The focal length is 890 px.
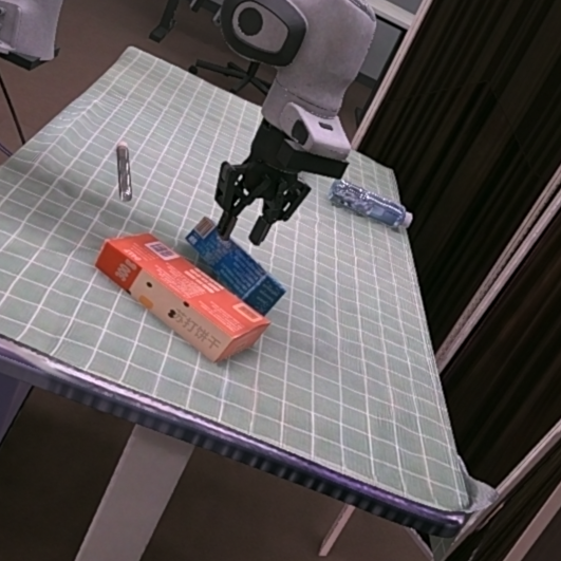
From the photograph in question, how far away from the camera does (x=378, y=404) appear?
1.17 m

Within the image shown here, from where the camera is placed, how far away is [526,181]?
2163 mm

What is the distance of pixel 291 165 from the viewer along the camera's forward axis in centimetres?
106.9

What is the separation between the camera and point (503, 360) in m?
1.70

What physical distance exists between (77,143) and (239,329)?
1.901 ft

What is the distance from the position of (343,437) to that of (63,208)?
0.52 meters

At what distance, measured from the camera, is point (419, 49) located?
2183 millimetres

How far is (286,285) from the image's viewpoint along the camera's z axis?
136.9cm

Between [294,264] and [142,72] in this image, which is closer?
[294,264]

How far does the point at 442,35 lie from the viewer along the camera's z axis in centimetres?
215.6

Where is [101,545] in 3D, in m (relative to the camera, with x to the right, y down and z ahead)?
(-0.249, 0.371, 1.242)

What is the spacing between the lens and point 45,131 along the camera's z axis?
58.68 inches

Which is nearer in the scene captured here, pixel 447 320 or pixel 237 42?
pixel 237 42

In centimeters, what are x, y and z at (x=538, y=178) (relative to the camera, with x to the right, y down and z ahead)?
(62.8, -25.0, 215.1)

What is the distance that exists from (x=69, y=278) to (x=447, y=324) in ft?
4.59

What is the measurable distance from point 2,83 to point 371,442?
1226 millimetres

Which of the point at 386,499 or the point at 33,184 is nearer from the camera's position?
the point at 386,499
